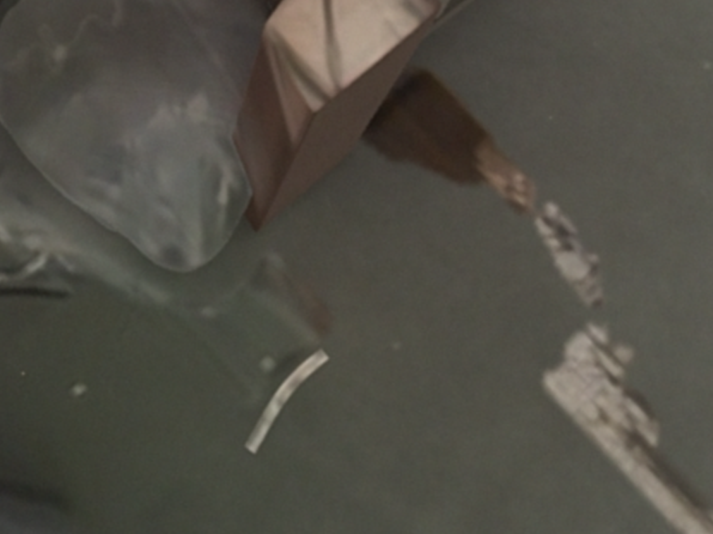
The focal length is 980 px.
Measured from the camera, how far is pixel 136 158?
126.1 centimetres

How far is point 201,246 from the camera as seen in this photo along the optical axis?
1312 millimetres

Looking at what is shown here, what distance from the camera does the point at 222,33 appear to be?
4.243 feet

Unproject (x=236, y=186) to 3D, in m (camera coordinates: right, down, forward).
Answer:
(-0.163, -0.111, 1.312)

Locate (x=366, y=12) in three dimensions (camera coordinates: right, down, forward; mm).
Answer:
(10, -275, 1032)

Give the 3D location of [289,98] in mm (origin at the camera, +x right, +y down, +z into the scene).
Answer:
(-73, -182, 1035)

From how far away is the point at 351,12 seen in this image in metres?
1.028

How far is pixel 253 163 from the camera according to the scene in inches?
50.08

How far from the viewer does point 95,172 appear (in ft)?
4.155

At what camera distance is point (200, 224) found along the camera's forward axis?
130.1 centimetres

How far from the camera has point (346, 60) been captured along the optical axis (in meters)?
1.016

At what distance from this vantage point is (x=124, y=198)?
127.2 centimetres
